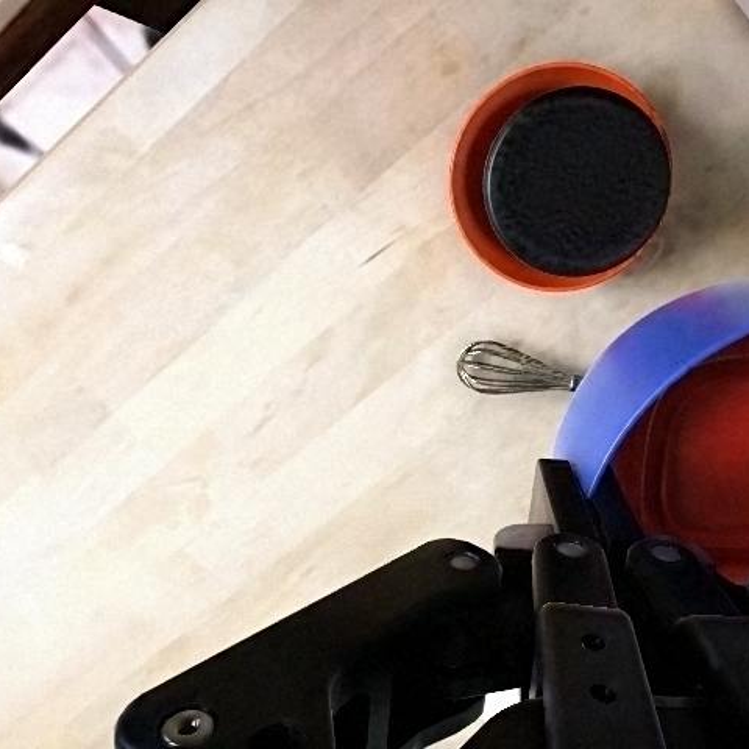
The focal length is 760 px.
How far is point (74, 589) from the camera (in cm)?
35.9
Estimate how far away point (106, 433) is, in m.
0.337
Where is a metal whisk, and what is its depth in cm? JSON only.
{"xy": [570, 386], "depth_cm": 31.4}
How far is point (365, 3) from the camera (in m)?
0.286
